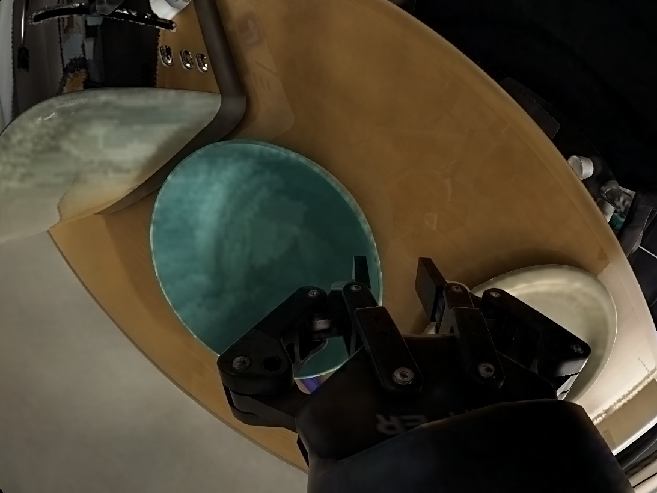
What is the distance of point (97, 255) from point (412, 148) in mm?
430

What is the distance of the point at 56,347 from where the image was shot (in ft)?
0.979

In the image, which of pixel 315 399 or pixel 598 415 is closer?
pixel 315 399

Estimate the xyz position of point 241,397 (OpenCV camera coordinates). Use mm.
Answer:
(-27, 46, 78)

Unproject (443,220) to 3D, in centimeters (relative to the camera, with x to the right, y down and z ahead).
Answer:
(8.5, -1.9, 20.4)

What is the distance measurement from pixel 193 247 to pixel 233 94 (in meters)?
0.128

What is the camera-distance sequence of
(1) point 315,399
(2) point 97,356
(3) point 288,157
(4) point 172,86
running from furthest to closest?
(2) point 97,356 → (3) point 288,157 → (4) point 172,86 → (1) point 315,399

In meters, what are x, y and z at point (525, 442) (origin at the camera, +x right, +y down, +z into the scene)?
(0.029, 0.030, 0.030)

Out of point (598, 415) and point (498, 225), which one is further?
point (598, 415)

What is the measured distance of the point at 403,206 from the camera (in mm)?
208

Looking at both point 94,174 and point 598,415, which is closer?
point 94,174

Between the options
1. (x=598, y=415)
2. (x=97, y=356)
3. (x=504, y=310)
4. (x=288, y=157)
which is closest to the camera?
(x=504, y=310)

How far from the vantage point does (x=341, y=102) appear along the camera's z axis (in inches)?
7.59

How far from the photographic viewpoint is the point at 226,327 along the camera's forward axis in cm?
23.2

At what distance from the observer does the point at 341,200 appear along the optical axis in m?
0.199

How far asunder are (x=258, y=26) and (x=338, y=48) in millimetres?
72

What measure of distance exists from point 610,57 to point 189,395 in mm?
688

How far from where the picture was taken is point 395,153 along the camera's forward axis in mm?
196

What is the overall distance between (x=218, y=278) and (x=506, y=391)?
235 mm

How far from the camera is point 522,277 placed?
7.11 inches

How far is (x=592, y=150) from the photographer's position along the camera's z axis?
2.358 feet

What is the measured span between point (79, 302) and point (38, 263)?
123mm

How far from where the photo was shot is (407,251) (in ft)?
0.719
